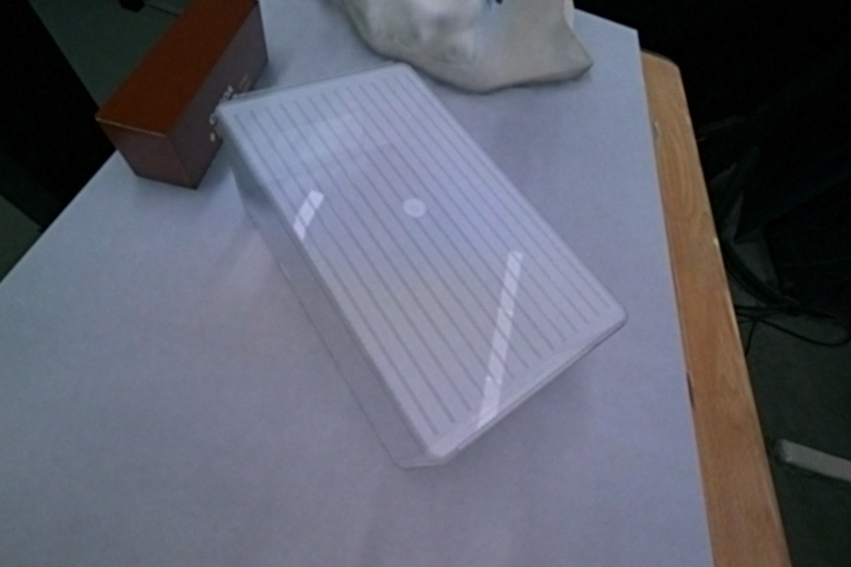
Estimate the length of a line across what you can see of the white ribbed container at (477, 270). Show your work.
Physical size: about 16.0 cm
Edges: (304, 306), (492, 159)
Size in pixels = sqrt((492 - 304)^2 + (306 - 159)^2) = 239 px
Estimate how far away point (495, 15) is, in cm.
33.1
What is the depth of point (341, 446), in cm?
21.5
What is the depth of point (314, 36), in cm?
38.0
